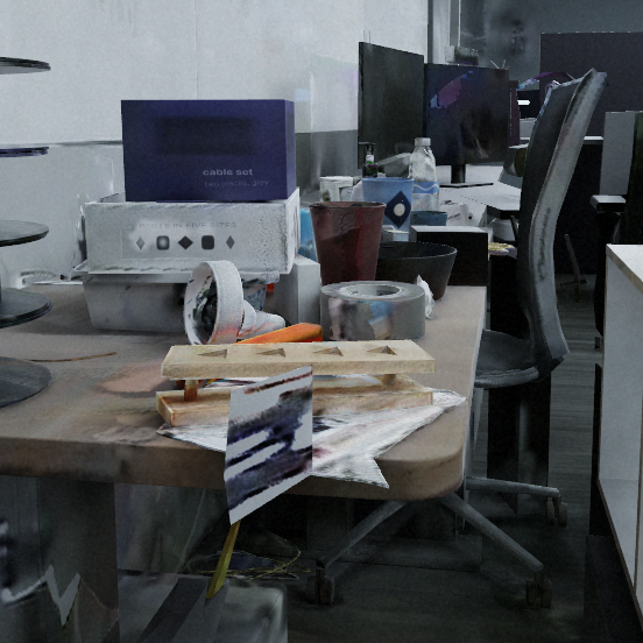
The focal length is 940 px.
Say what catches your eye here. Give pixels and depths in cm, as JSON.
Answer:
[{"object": "wooden rack", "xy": [203, 366], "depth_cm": 70.8}, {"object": "papers", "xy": [285, 439], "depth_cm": 61.8}]

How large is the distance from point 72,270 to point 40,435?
0.354 meters

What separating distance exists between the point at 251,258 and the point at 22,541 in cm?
35.8

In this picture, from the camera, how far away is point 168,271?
0.994 meters

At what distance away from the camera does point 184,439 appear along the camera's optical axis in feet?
2.245

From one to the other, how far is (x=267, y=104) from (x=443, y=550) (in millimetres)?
1464

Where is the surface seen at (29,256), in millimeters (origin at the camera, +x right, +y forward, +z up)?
(-416, 1363, 95)

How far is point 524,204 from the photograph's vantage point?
2199 millimetres

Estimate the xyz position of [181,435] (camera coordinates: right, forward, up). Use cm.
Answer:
(-10.1, 69.4, -8.0)

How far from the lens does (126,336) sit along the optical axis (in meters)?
1.021

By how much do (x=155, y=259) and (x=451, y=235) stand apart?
1.540 ft

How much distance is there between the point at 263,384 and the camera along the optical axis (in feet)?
2.015

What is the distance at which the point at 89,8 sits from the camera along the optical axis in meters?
1.494

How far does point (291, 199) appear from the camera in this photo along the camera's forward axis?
1032 mm

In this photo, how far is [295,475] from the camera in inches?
24.50
